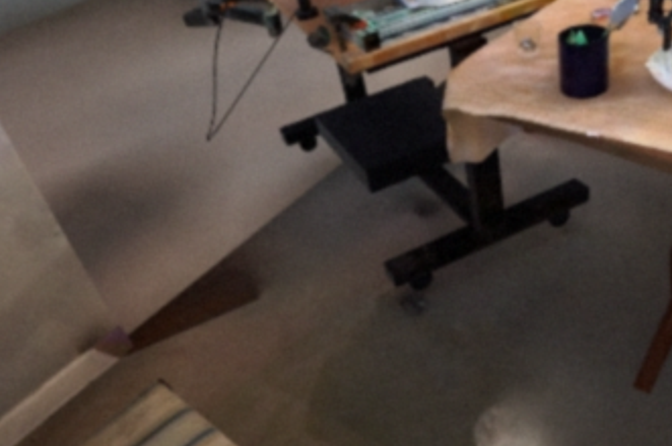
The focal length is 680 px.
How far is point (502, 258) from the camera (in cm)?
204.4
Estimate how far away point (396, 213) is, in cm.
232.1
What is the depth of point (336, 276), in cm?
210.1
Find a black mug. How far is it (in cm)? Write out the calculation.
Pixel: (575, 59)
Opposite edges: (582, 24), (582, 99)
Size in pixels = 99 - 24 = 75 px
Physical size ≈ 12.7 cm
Depth = focal length * physical size / size in pixels = 680 * 12.7 / 75 = 115.1 cm
